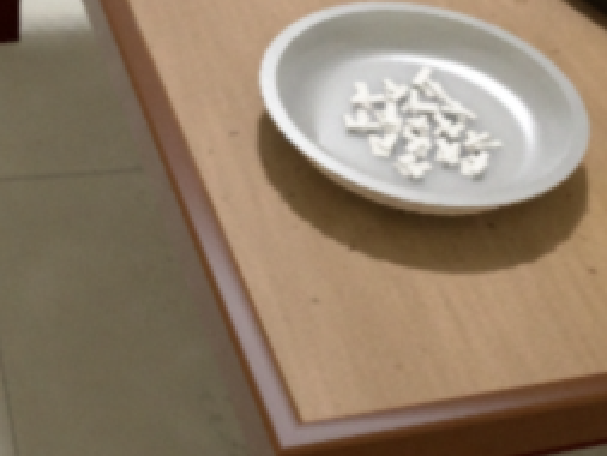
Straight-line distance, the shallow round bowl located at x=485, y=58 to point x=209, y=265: 28.7 centimeters.
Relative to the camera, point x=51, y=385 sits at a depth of 138.2 centimeters.
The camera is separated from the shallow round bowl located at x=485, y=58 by 93.8 centimeters.
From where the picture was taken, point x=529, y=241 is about 82.9 centimeters away.
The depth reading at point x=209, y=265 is 75.7 centimeters.
